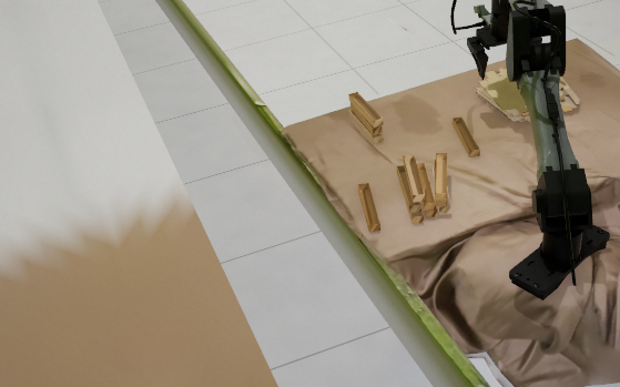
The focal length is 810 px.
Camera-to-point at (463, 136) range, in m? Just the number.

1.72

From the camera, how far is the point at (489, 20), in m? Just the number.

1.70

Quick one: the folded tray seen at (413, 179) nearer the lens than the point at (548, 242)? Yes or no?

no

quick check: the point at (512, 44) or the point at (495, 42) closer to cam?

point at (512, 44)

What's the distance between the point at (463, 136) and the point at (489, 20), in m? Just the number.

0.25

